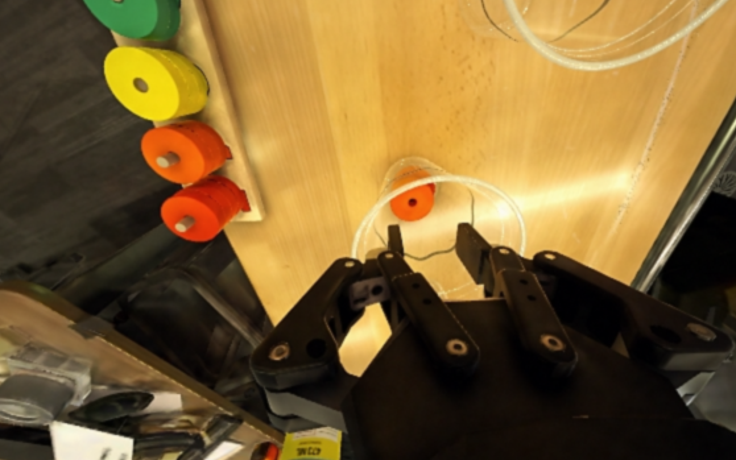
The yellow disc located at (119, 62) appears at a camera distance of 5.8 inches.
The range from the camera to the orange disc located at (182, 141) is 6.7 inches.
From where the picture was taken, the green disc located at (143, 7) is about 5.7 inches away.
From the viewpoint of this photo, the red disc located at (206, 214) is 7.3 inches away.
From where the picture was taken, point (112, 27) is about 5.9 inches away.
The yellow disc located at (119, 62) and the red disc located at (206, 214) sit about 3.6 inches from each other.
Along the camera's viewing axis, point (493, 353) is 2.6 inches out.
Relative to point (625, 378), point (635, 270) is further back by 8.4 inches.
